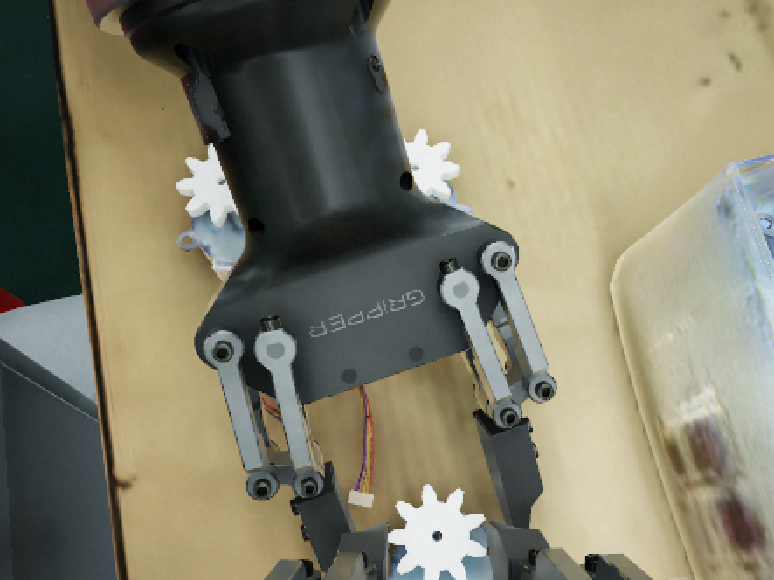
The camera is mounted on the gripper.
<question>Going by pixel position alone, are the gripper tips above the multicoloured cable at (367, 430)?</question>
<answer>No.</answer>
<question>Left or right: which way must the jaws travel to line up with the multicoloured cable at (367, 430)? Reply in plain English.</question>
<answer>With respect to the fingers, the multicoloured cable at (367, 430) is located on the left.</answer>
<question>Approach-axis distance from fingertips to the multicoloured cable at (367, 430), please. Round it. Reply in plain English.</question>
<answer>Ignoring sideways offset, the multicoloured cable at (367, 430) is ahead of the fingertips along the tool axis by 3 centimetres.</answer>
